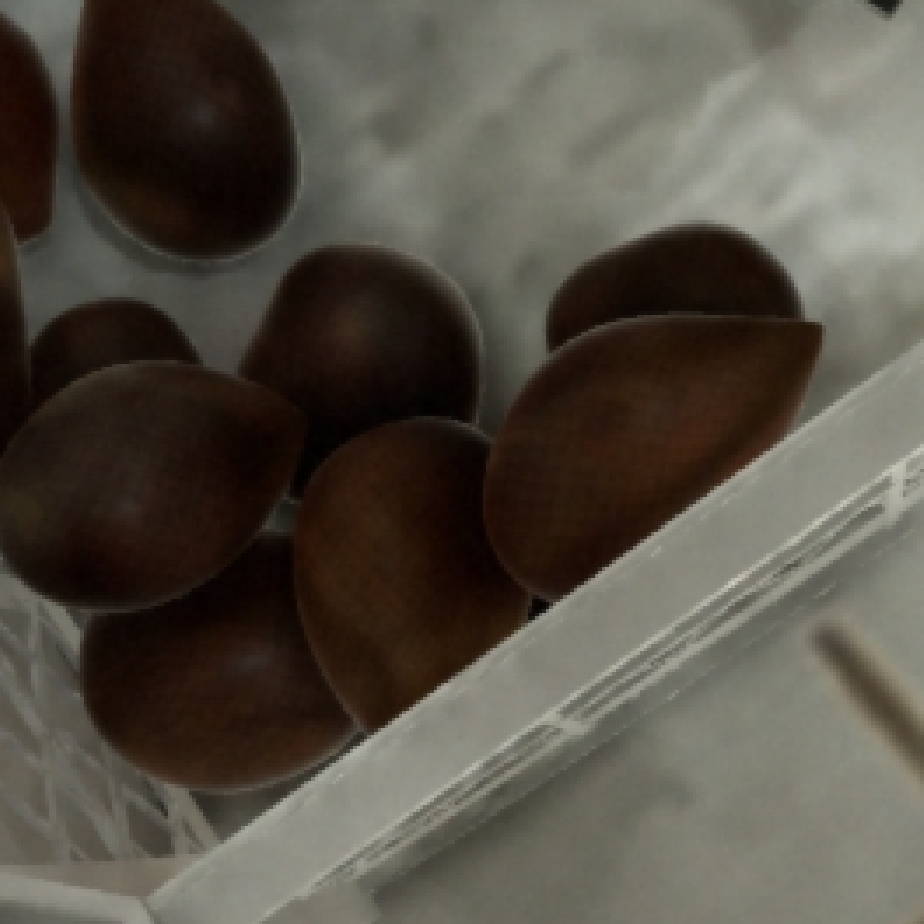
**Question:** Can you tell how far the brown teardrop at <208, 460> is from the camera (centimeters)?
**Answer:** 38.6

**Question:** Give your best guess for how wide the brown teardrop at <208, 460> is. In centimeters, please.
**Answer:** 5.9

